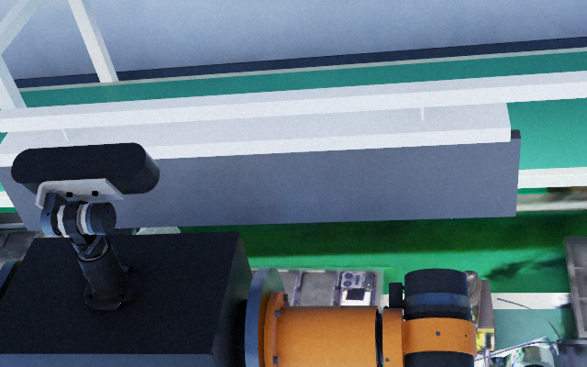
Point (187,155) vs point (28,362), which is nearer the lens? Tell me briefly. -> Of point (187,155) and point (28,362), nearest the camera position is point (28,362).
Range to point (220,233) (m)? Tell me briefly. -> The estimated depth of point (220,233) from the camera is 0.858 meters.
whats closer to the camera point (526,294) or point (187,317)
Tell me briefly. -> Between point (526,294) and point (187,317), the one more in the foreground is point (187,317).
